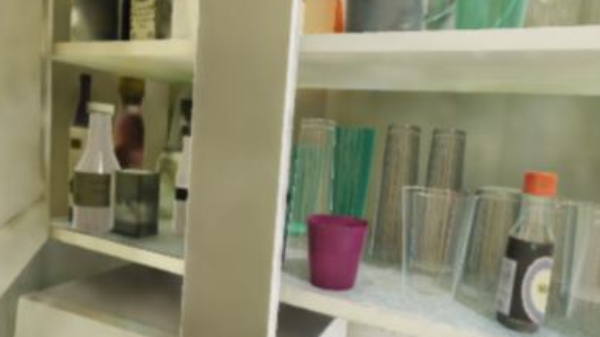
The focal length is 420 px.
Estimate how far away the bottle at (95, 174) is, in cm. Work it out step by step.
Real size ≈ 21.2 cm
Opposite edges: (86, 231), (108, 103)
Apparent size = √((108 − 86)² + (231 − 103)²) = 130 px
Depth = focal length × real size / apparent size = 420 × 21.2 / 130 = 68.5 cm
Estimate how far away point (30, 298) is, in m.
0.635
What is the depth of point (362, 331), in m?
0.787
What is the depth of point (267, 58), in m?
0.096
